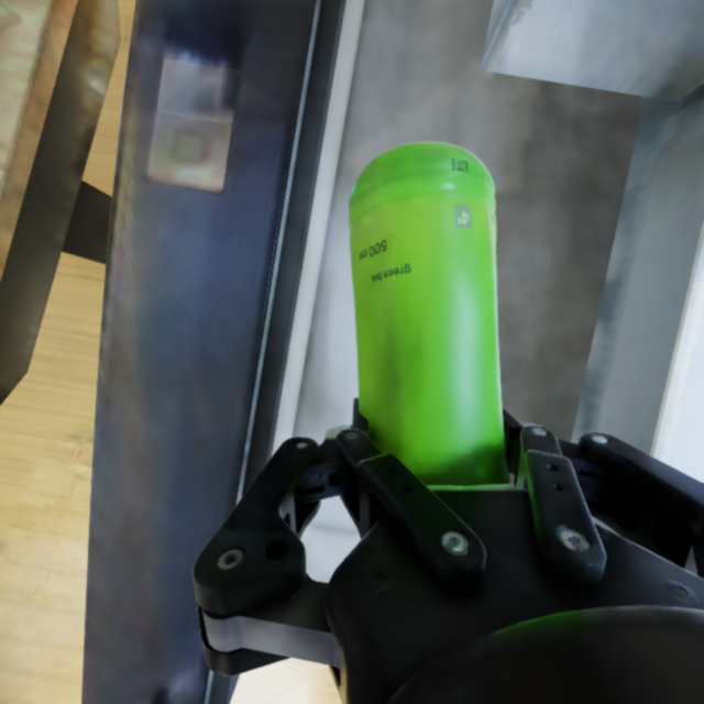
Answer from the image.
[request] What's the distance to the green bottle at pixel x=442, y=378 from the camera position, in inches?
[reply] 4.5 in
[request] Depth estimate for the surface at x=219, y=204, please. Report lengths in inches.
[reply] 7.3 in
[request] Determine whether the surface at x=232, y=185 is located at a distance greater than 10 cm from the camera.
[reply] yes
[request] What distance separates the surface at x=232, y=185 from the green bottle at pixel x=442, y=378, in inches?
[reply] 6.6 in
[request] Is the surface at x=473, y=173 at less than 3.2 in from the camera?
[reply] no
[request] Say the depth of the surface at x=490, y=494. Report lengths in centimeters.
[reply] 9.0 cm
